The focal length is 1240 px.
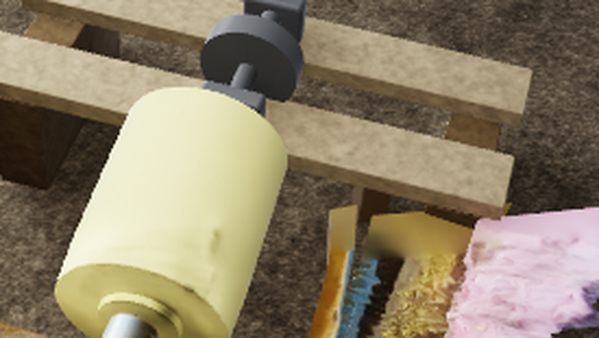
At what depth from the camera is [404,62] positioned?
2817 millimetres

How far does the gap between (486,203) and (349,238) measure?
0.312m

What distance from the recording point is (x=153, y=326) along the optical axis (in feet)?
7.222

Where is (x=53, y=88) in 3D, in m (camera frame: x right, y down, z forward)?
(-0.535, -0.176, 2.696)

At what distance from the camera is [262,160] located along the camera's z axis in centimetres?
236.0

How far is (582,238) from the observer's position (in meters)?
2.625

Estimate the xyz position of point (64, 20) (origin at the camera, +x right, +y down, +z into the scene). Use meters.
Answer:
(-0.554, -0.349, 2.911)

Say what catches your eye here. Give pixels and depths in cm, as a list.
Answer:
- pink cloth (486, 332): 234.2 cm

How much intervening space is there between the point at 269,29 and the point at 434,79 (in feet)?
1.385

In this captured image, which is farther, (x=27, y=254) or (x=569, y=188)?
(x=569, y=188)

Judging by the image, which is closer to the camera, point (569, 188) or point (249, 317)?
point (249, 317)

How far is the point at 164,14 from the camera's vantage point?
2.872 meters

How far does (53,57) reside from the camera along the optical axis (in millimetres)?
2757

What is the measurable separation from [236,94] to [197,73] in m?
0.689

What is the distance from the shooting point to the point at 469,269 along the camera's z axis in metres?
2.492

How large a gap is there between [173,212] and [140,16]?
80.9cm

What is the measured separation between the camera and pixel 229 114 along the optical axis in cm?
235.0

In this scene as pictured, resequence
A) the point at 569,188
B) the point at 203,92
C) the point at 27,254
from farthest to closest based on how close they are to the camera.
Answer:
the point at 569,188 → the point at 27,254 → the point at 203,92
